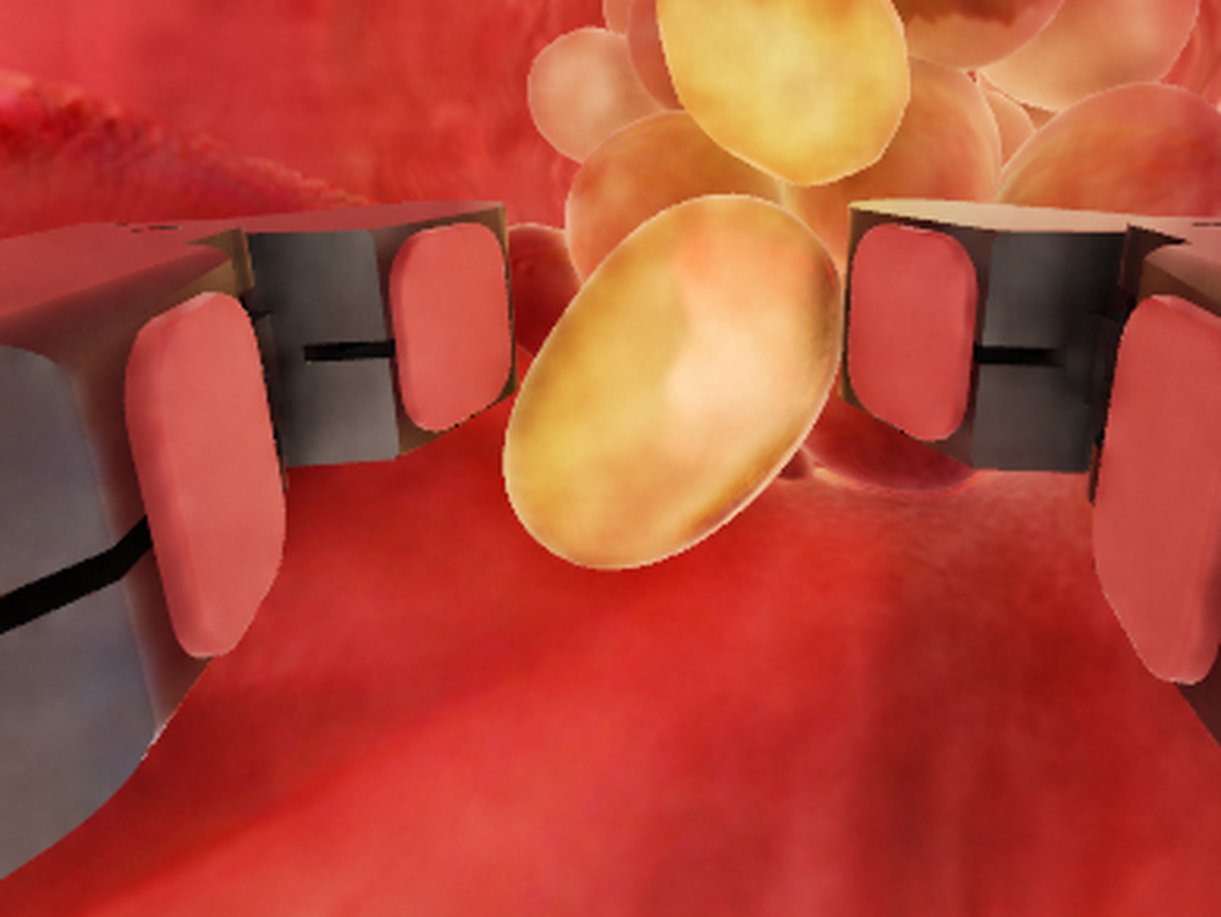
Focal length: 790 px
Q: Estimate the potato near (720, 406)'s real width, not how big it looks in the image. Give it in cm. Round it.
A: 5 centimetres
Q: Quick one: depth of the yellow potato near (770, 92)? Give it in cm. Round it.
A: 16 centimetres
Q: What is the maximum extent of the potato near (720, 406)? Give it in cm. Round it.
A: 8 centimetres
